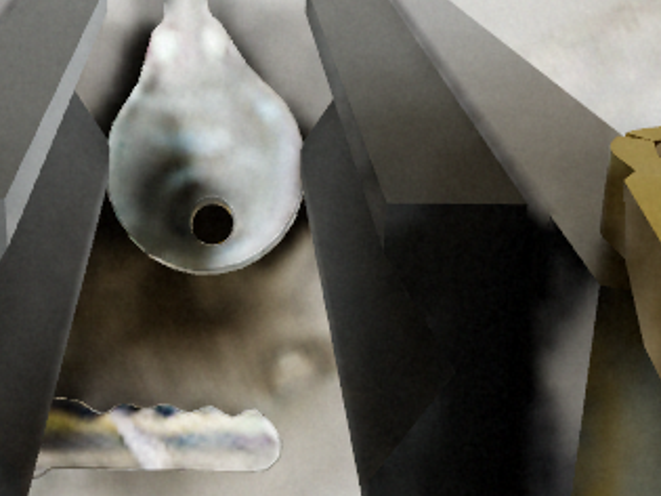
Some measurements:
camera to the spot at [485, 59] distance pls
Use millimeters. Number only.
96
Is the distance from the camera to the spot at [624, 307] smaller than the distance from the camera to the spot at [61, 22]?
Yes.
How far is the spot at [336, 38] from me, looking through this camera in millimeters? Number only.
106
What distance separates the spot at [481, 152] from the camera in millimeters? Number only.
77
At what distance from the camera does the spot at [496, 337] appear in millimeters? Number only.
71
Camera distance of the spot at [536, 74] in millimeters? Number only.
92
